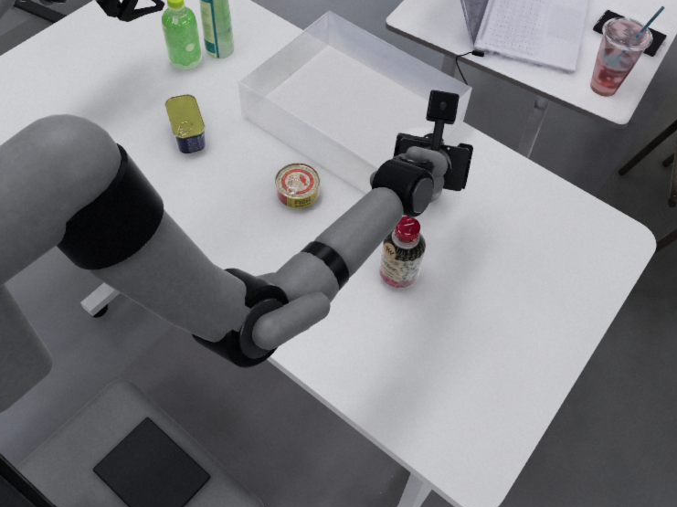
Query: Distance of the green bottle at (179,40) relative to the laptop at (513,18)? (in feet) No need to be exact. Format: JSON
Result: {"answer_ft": 3}
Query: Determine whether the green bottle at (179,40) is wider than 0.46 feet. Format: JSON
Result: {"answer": false}
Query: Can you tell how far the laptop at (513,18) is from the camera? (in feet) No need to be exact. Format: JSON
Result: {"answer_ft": 6}
